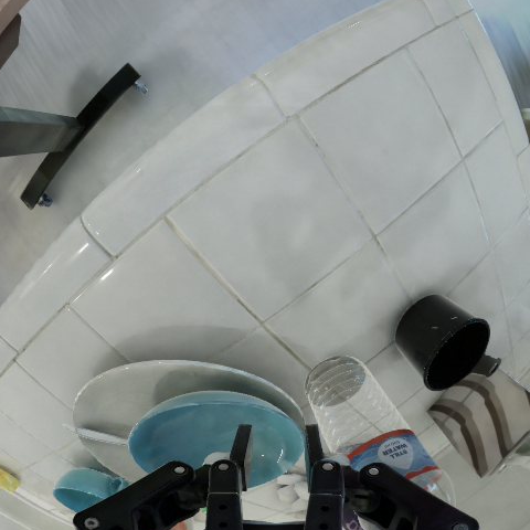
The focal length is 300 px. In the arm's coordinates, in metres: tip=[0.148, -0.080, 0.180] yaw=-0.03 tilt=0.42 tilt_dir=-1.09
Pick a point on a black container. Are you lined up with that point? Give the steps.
Black container: at (448, 358)
Going straight down, the gripper lands at: (253, 342)
Offset right in the picture ~ 0.187 m
Offset up in the picture ~ -0.040 m
Picture right, in the arm's axes = (cos(yaw), sin(yaw)) = (cos(-0.03), sin(-0.03)) = (1.000, -0.030)
Picture up, in the arm's axes = (-sin(yaw), cos(yaw)) = (0.030, 1.000)
Move = offset right * picture right + offset up * picture up = 0.187 * (1.000, -0.030) + (-0.040) * (0.030, 1.000) = (0.186, -0.046) m
Target = tip + move = (0.148, -0.080) + (0.186, -0.046) = (0.334, -0.126) m
Length of the move = sqrt(0.186**2 + (-0.046)**2) = 0.192 m
Lined up (within 0.02 m)? 0.192 >= 0.02, so no
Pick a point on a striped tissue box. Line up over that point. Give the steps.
Striped tissue box: at (500, 403)
Going straight down, the gripper lands at: (253, 342)
Offset right in the picture ~ 0.268 m
Offset up in the picture ~ -0.112 m
Picture right, in the arm's axes = (cos(yaw), sin(yaw)) = (cos(-0.03), sin(-0.03)) = (1.000, -0.030)
Picture up, in the arm's axes = (-sin(yaw), cos(yaw)) = (0.030, 1.000)
Move = offset right * picture right + offset up * picture up = 0.268 * (1.000, -0.030) + (-0.112) * (0.030, 1.000) = (0.265, -0.120) m
Target = tip + move = (0.148, -0.080) + (0.265, -0.120) = (0.413, -0.200) m
Length of the move = sqrt(0.265**2 + (-0.120)**2) = 0.291 m
Lined up already (within 0.02 m)? 0.291 >= 0.02, so no
